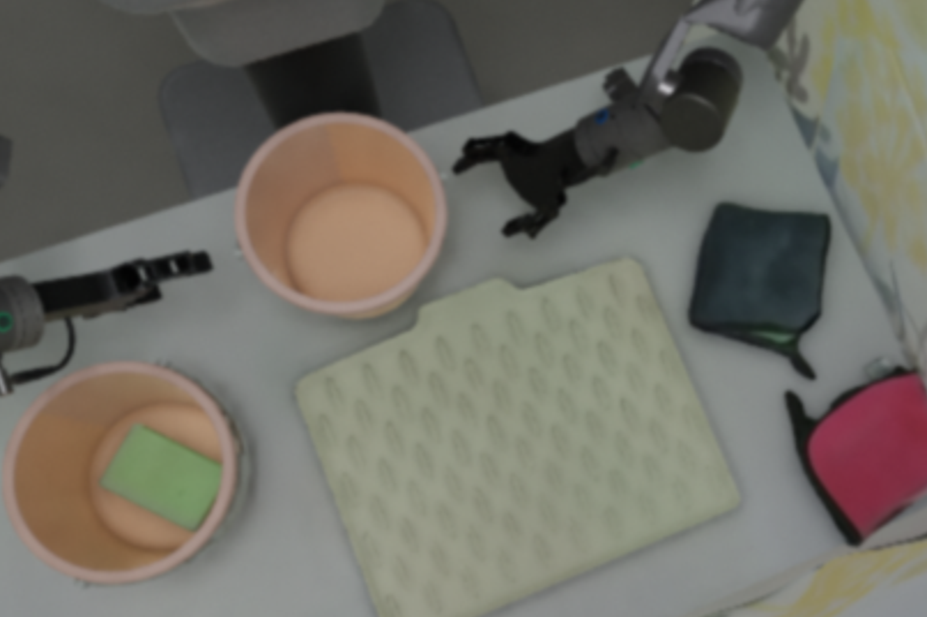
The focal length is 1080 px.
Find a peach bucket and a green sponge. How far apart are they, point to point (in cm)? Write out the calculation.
Peach bucket: at (309, 242), depth ≈ 115.4 cm
Green sponge: at (171, 475), depth ≈ 107.1 cm
Gap in the image plane ≈ 26.3 cm
Depth gap = 115.4 − 107.1 = 8.3 cm
Total distance = √(gap in the image plane² + depth gap²) = √(26.3² + 8.3²) = 27.6 cm
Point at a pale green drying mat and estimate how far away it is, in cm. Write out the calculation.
Location: (525, 438)
Edge pixels: (338, 508), (682, 362)
Apparent size = √((682 − 338)² + (508 − 362)²) = 374 px
Physical size ≈ 39.4 cm
Depth = focal length × physical size ÷ apparent size = 1080 × 39.4 ÷ 374 = 113.8 cm
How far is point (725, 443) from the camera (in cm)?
118.2
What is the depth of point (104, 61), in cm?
189.8
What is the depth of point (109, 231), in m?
1.130
